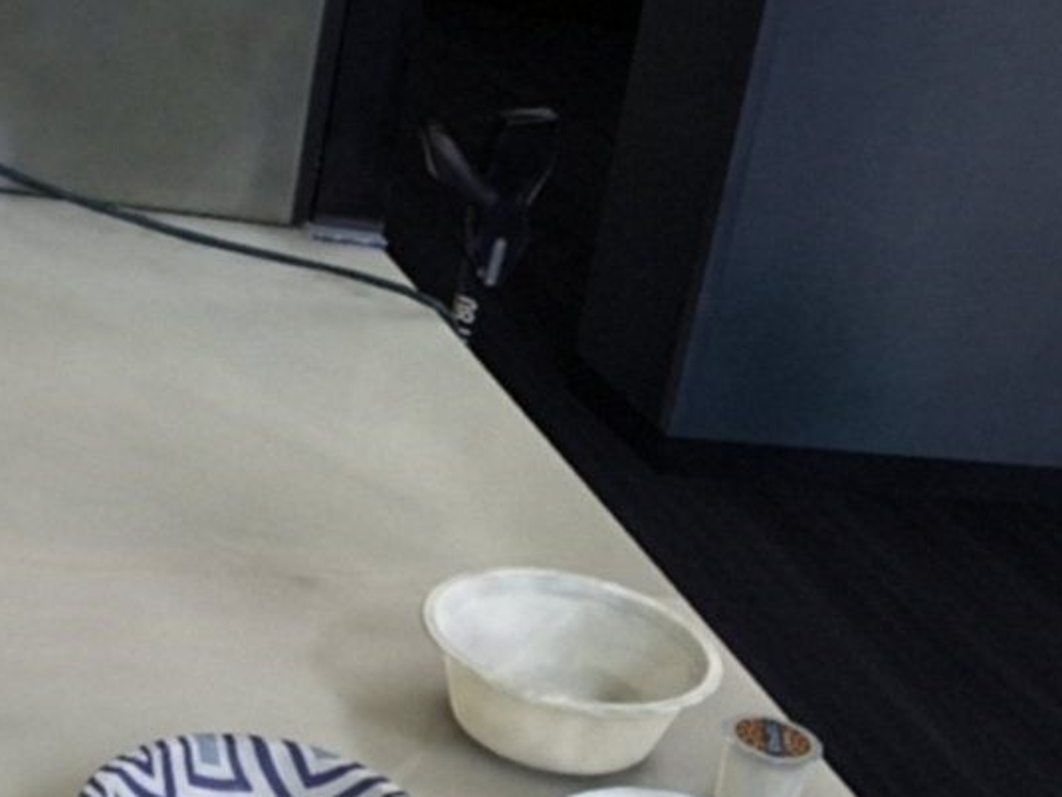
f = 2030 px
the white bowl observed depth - 1093 mm
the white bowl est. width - 131 mm
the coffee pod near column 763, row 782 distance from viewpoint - 986 mm
